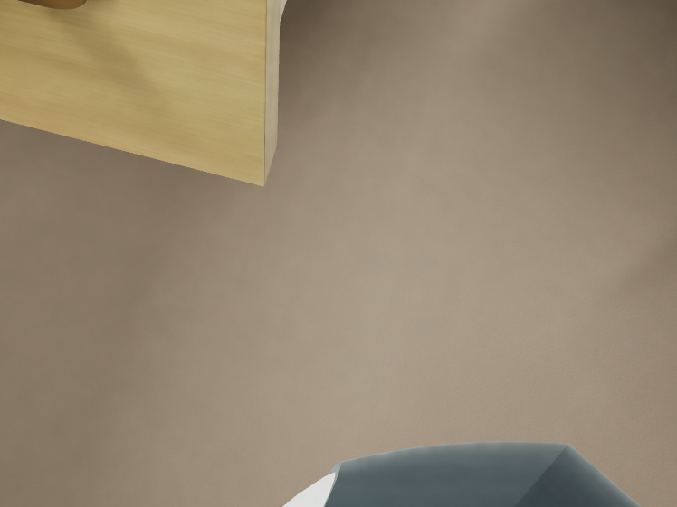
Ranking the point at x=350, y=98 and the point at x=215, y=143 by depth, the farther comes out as the point at x=350, y=98.
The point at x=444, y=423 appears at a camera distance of 830 mm.
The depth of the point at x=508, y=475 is 368 mm.
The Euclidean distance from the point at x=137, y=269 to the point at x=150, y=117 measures 197 mm.
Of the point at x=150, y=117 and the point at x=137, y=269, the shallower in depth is the point at x=150, y=117.
